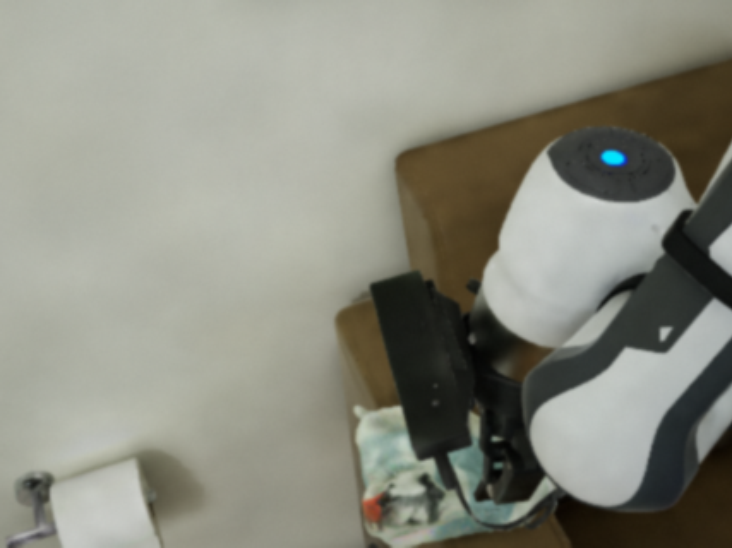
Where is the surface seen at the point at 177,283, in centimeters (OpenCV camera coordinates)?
(-20.7, 1.0, 113.1)

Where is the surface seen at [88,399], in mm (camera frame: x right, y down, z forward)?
(-324, 147, 1201)

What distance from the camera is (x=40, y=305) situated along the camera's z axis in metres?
1.085

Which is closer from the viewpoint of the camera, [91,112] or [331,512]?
[91,112]

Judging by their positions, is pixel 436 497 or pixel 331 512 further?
pixel 331 512

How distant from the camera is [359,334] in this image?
1.134 m

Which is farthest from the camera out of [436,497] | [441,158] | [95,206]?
[441,158]

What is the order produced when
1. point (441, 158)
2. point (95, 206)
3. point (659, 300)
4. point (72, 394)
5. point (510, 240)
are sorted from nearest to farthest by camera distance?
point (659, 300), point (510, 240), point (95, 206), point (441, 158), point (72, 394)

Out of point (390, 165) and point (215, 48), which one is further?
point (390, 165)

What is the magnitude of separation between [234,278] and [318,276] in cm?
10.2

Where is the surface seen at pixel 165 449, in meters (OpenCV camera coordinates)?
(-0.254, 0.223, 1.306)

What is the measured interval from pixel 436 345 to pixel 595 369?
0.192 m

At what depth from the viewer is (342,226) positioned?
1.161 metres

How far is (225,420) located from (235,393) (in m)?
0.050

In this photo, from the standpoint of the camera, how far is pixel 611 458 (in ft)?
1.713

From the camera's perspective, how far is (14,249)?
1027 millimetres

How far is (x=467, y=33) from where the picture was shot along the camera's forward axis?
1.047 meters

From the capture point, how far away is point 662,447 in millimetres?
509

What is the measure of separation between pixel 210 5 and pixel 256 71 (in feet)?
0.278

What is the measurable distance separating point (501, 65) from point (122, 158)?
0.404 m

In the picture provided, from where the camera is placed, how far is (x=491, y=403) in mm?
728

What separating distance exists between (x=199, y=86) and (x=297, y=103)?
0.104 m

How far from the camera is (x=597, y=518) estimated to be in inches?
48.12
